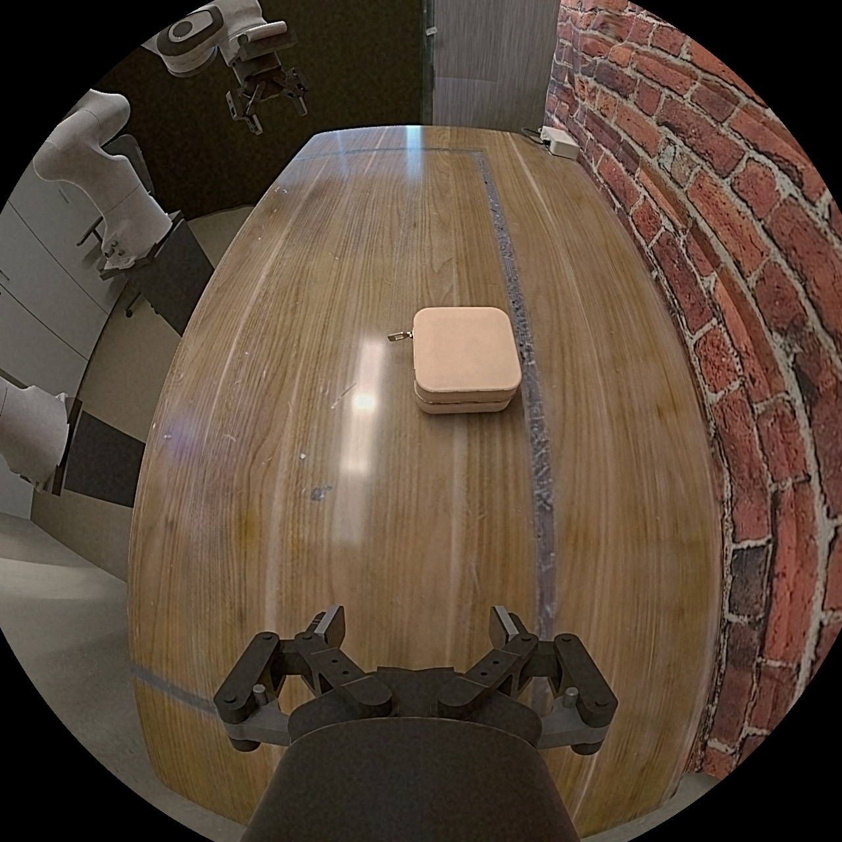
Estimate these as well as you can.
fingertip-to-spot at 458,633 distance (centimetres) ... 11.4
nearest to tool tip (the spot at 349,345 vs the spot at 234,580) ... spot at 234,580
TCP to the pink jewelry box near 454,352 along tool axis (centimetres) ... 10.1
tool-frame planar end effector move to the pink jewelry box near 454,352 (centimetres; positive means right and down) ... (3.3, -19.3)
